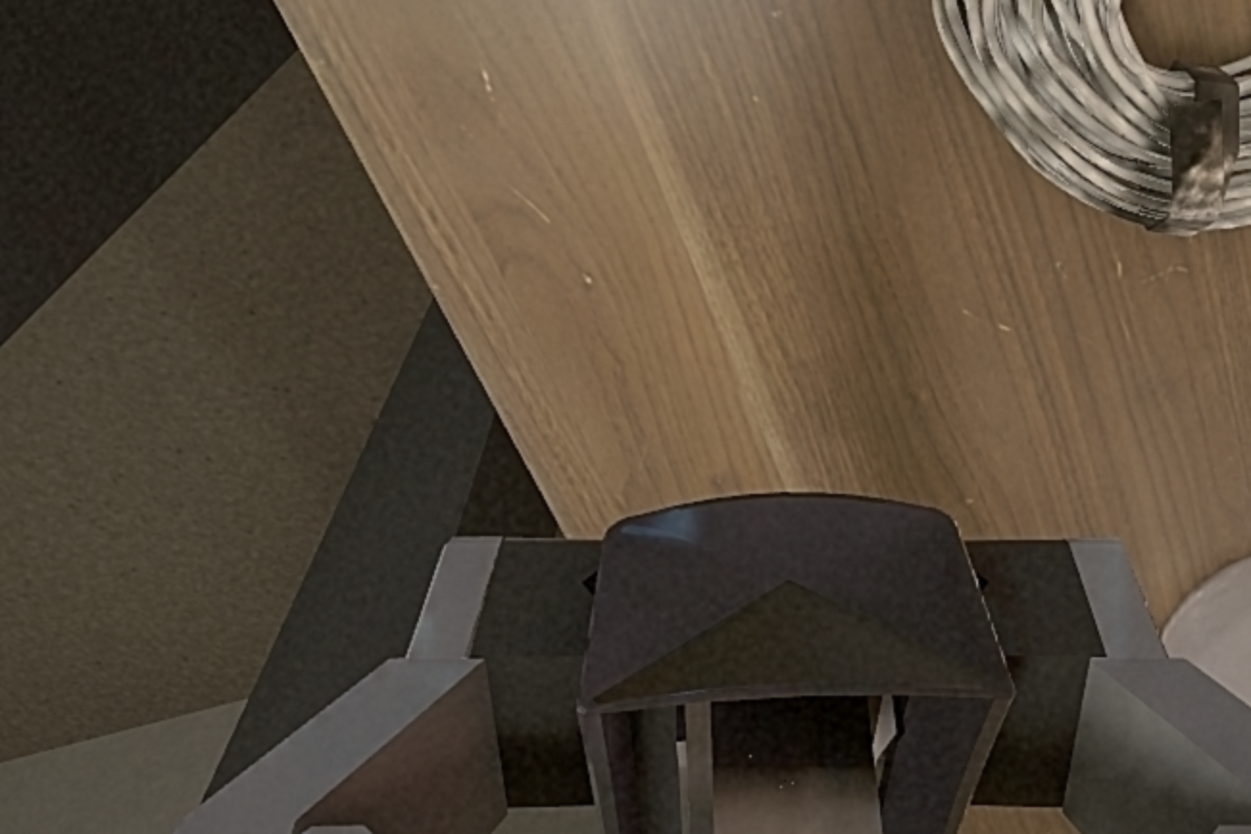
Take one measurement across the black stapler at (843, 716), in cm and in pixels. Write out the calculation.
Real size ≈ 3.1 cm
Edge pixels: (578, 716), (1004, 716)
Size in pixels = 1004 − 578 = 426 px
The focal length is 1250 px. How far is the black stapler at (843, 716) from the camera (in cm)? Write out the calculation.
Depth = focal length × real size ÷ size in pixels = 1250 × 3.1 ÷ 426 = 9.1 cm
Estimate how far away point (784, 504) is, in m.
0.101
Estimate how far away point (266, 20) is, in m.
0.959
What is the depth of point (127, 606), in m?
1.780
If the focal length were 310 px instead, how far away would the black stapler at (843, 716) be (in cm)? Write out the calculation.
Depth = focal length × real size ÷ size in pixels = 310 × 3.1 ÷ 426 = 2.3 cm
